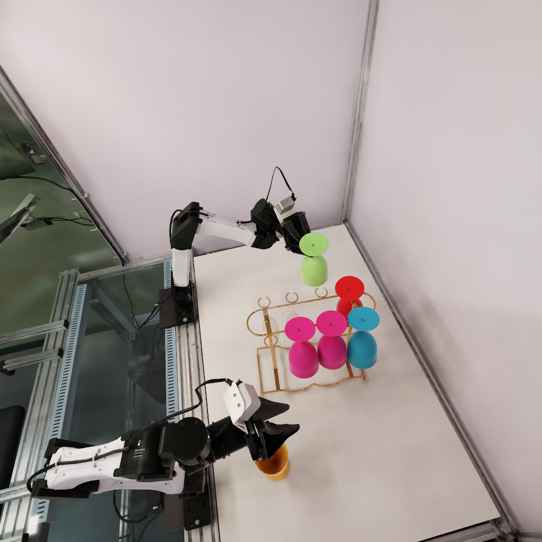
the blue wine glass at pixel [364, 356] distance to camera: 84.1 cm
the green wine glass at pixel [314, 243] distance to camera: 85.5 cm
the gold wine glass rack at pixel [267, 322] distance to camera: 82.3 cm
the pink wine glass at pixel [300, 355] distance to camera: 82.8 cm
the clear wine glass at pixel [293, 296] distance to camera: 86.7 cm
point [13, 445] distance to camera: 136.3 cm
